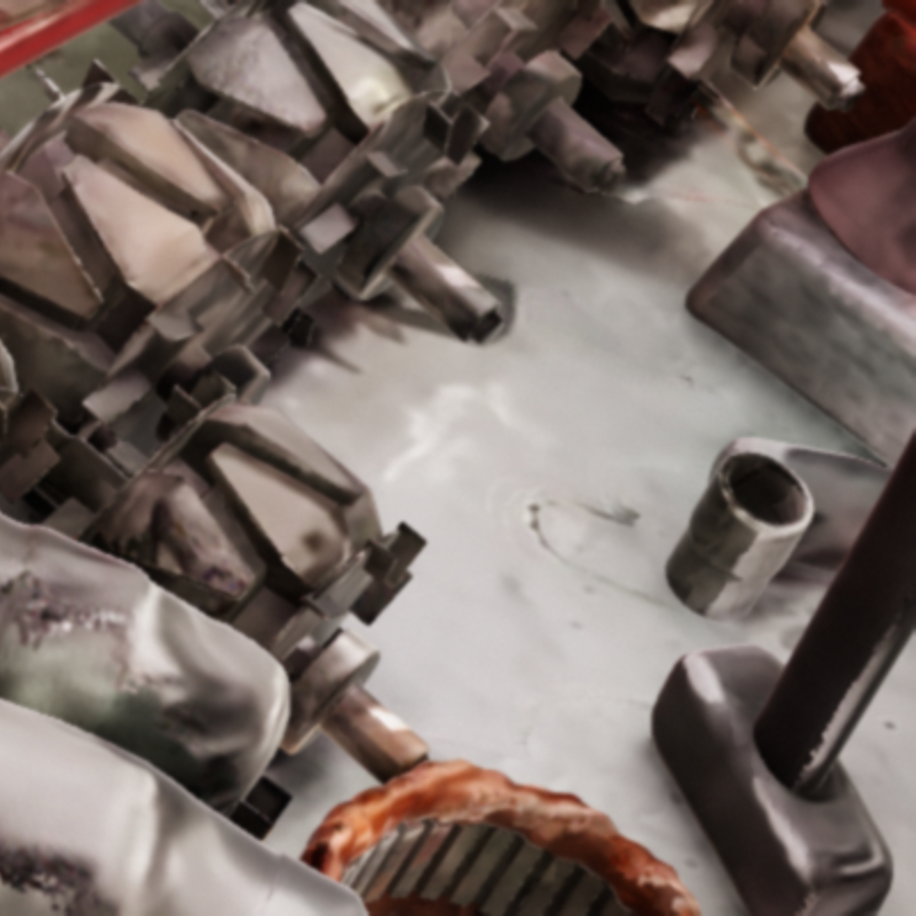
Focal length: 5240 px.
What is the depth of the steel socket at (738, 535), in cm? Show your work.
Real size ≈ 4.8 cm
Edge pixels: (691, 611), (783, 465)
Size in the image = √((783 - 691)² + (611 - 465)²) = 173 px
Distance = focal length · real size / size in the image = 5240 · 4.8 / 173 = 145.4 cm
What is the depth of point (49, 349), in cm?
133.7
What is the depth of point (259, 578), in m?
1.28
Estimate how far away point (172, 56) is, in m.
1.43
